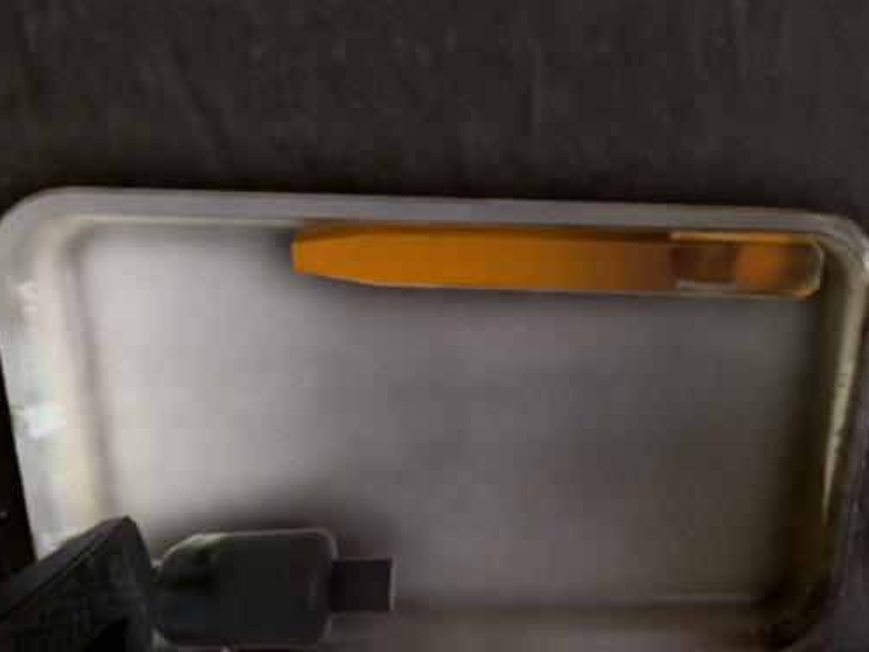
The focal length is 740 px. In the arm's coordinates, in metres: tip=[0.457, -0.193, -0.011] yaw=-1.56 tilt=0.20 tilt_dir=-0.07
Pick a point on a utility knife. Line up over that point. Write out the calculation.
Utility knife: at (655, 260)
Going straight down, the gripper lands at: (501, 392)
Gap right in the image ≈ 0.026 m
Gap up in the image ≈ 0.028 m
Image right, in the arm's axes = (cos(yaw), sin(yaw)) = (cos(-1.56), sin(-1.56)) = (0.011, -1.000)
Image up, in the arm's axes = (-sin(yaw), cos(yaw)) = (1.000, 0.011)
Move = gap right × image right + gap up × image up = 0.026 × (0.011, -1.000) + 0.028 × (1.000, 0.011) = (0.028, -0.026) m
Goal = tip + move = (0.457, -0.193) + (0.028, -0.026) = (0.485, -0.219) m
Distance to move = √(0.028² + (-0.026)²) = 0.038 m
Lined up before moving (within 0.02 m)? 0.038 ≥ 0.02, so no
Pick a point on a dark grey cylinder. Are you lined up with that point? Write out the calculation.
Dark grey cylinder: at (257, 604)
Going straight down, the gripper lands at: (501, 392)
Gap right in the image ≈ -0.044 m
Gap up in the image ≈ -0.028 m
Image right, in the arm's axes = (cos(yaw), sin(yaw)) = (cos(-1.56), sin(-1.56)) = (0.011, -1.000)
Image up, in the arm's axes = (-sin(yaw), cos(yaw)) = (1.000, 0.011)
Move = gap right × image right + gap up × image up = -0.044 × (0.011, -1.000) + (-0.028) × (1.000, 0.011) = (-0.028, 0.044) m
Goal = tip + move = (0.457, -0.193) + (-0.028, 0.044) = (0.429, -0.149) m
Distance to move = √((-0.028)² + 0.044²) = 0.052 m
Lined up (within 0.02 m)? 0.052 ≥ 0.02, so no
